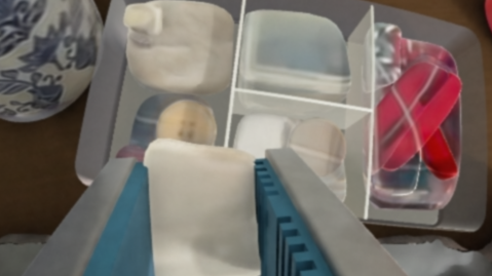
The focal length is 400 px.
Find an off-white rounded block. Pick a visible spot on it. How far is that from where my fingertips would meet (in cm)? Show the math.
Where the fingertips would meet: at (204, 204), depth: about 8.6 cm
Off-white rounded block: at (164, 62), depth: about 16.3 cm
Ahead = object depth - fingertip depth = 16.3 - 8.6 = 7.7 cm
Right of the fingertips: about -1.7 cm
Down from the fingertips: about -4.8 cm
Distance = sqrt(ahead^2 + right^2 + down^2) = sqrt(7.7^2 + (-1.7)^2 + (-4.8)^2) = 9.2 cm
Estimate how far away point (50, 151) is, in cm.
17.6
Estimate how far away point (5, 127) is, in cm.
17.8
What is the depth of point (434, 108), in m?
0.150
